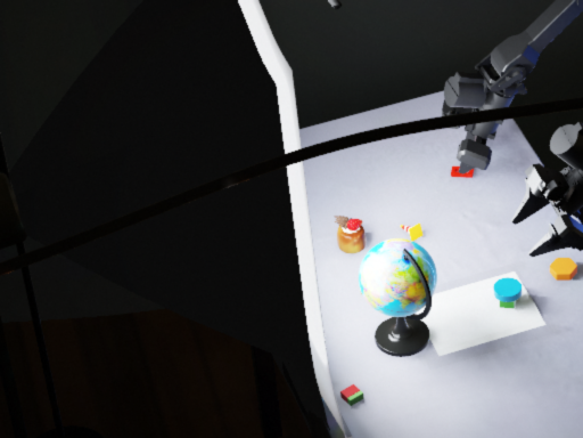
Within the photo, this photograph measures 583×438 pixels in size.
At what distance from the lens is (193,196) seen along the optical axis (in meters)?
2.862

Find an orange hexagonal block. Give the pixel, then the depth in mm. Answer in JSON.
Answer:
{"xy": [566, 268], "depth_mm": 4251}

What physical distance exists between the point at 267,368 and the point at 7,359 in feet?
2.925

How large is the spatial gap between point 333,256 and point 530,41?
21.43 inches

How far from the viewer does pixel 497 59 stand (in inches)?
169.79

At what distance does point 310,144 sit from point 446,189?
313mm

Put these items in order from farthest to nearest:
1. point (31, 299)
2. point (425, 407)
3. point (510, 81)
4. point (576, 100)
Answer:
point (31, 299) → point (510, 81) → point (425, 407) → point (576, 100)

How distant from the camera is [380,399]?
405.8 centimetres

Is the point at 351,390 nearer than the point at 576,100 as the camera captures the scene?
No

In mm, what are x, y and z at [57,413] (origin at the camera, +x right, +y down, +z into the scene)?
(-499, 414, 4930)

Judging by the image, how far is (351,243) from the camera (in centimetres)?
433.8

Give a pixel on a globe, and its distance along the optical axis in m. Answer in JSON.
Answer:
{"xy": [400, 276], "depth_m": 4.008}

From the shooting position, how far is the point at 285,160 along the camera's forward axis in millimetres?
2899

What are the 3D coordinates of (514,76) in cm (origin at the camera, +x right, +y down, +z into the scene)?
(41.3, -26.3, 429.0)

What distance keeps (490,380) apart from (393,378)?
171 mm

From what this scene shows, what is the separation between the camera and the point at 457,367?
4.102 metres

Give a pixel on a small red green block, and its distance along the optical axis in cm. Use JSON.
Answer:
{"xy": [347, 395], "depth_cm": 405.3}

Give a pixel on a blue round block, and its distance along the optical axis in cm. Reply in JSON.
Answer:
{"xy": [503, 286], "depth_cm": 419.1}

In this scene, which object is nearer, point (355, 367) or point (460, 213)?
point (355, 367)

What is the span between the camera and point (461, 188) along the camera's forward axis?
4473 millimetres

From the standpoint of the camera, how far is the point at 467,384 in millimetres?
4067
